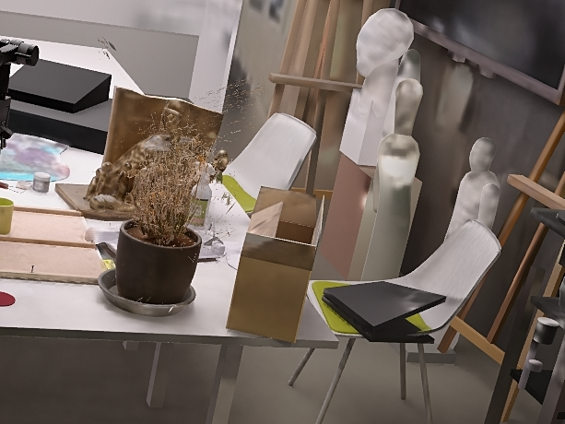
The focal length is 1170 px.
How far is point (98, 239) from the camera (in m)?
3.637
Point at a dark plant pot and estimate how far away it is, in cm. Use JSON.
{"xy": [170, 267], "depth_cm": 313.4}
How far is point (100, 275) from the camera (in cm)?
327.8
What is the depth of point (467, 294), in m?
4.077
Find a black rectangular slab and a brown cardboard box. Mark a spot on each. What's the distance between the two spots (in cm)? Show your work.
Black rectangular slab: at (382, 318), depth ≈ 401.4 cm
Brown cardboard box: at (275, 276), depth ≈ 313.1 cm
Difference in the image plane ≈ 44.0 cm
Depth difference = 401.4 − 313.1 = 88.3 cm
Straight-line distance = √(difference in the image plane² + depth difference²) = √(44.0² + 88.3²) = 98.7 cm
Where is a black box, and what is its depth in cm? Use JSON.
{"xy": [66, 85], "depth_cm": 477.3}
